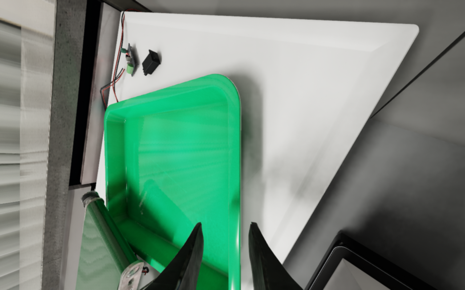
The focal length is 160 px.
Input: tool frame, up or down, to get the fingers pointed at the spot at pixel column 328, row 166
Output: For pointing at the spot at pixel column 328, row 166, the required vertical shift in the gripper's own frame is up.
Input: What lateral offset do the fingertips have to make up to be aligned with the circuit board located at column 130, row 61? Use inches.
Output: The off-center distance of the circuit board from the gripper centerline is 7.6 inches left.
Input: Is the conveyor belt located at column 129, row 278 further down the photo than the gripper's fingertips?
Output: Yes.
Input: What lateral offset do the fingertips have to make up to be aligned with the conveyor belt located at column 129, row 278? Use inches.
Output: The off-center distance of the conveyor belt located at column 129, row 278 from the gripper centerline is 5.4 inches left.
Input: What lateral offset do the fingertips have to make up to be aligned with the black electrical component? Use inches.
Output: The off-center distance of the black electrical component from the gripper centerline is 5.1 inches left.
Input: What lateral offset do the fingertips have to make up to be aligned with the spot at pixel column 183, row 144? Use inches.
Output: The off-center distance of the spot at pixel column 183, row 144 from the gripper centerline is 2.7 inches left.
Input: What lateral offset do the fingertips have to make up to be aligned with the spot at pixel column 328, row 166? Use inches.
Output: The off-center distance of the spot at pixel column 328, row 166 from the gripper centerline is 3.3 inches right.
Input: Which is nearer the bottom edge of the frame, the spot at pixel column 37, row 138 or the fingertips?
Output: The fingertips are nearer the bottom of the frame than the spot at pixel column 37, row 138.
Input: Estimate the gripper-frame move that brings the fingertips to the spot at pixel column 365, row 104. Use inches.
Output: Measured from the fingertips in the gripper's frame, the spot at pixel column 365, row 104 lies 4.0 inches right, 3.8 inches up and 0.9 inches forward.
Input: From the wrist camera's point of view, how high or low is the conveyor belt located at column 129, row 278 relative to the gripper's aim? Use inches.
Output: The gripper-frame vertical offset from the gripper line to the conveyor belt located at column 129, row 278 comes out to 5.4 inches down.
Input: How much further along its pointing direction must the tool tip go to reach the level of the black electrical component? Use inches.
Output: To be level with the black electrical component, the gripper must still advance 7.4 inches.
